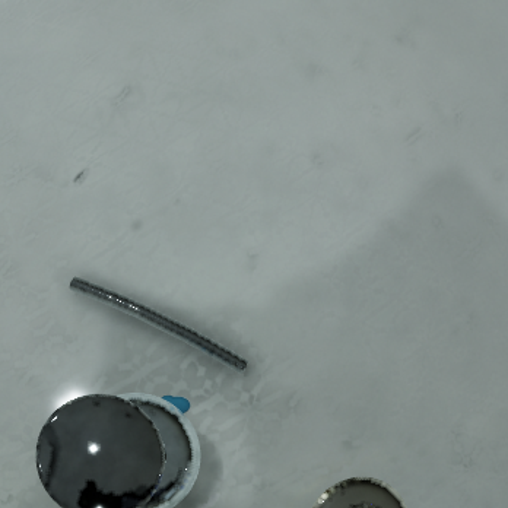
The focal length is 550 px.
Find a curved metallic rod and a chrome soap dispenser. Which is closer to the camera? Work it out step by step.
Curved metallic rod: at (174, 326), depth ≈ 23.1 cm
Chrome soap dispenser: at (91, 456), depth ≈ 14.1 cm
Depths: 14.1 < 23.1
Closer: chrome soap dispenser
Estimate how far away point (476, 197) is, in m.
0.260
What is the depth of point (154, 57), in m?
0.302
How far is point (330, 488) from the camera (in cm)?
20.4
